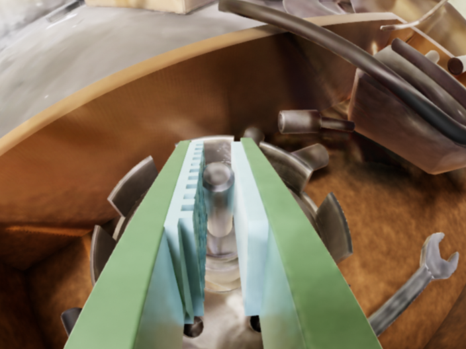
- Would moving the gripper 50 mm in its pointing direction leave it still before the silver open end wrench seen at (428, 265)? (Y/N)
- N
- How far do I need to slide sideways to line up with the silver open end wrench seen at (428, 265)?
- 175 mm right
